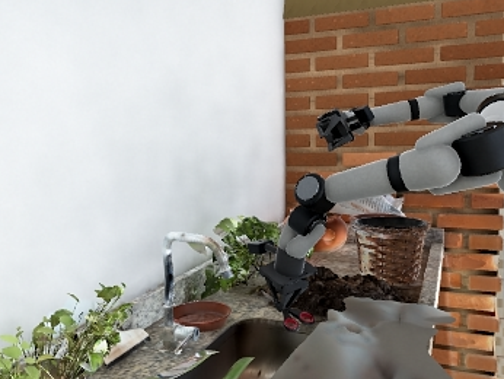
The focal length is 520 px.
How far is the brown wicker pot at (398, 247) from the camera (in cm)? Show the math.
Actual size: about 16.8 cm
Opposite edges: (357, 251), (422, 251)
Size in the image = 422 - 357 = 65 px
Distance from the camera = focal length * actual size / size in the image = 520 * 16.8 / 65 = 134.4 cm
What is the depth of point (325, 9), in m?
1.941
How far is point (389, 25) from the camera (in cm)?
184.8
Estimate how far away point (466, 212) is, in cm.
180.9
